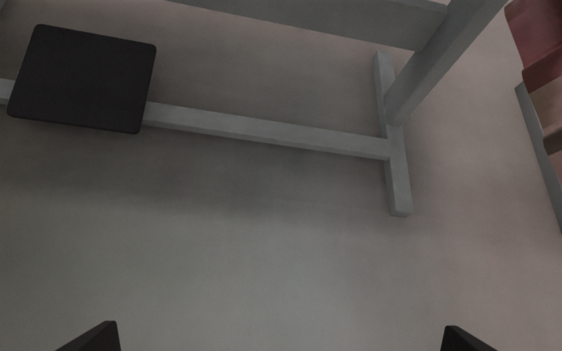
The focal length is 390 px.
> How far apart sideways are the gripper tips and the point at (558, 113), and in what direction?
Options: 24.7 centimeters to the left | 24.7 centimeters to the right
24.7 centimeters to the right
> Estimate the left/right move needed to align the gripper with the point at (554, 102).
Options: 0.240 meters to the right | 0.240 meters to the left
0.240 meters to the right
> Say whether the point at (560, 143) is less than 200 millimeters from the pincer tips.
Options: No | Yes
No
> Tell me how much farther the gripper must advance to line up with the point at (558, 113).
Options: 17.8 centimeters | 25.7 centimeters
25.7 centimeters
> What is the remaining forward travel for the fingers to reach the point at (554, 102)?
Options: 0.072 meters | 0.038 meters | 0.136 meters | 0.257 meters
0.257 meters
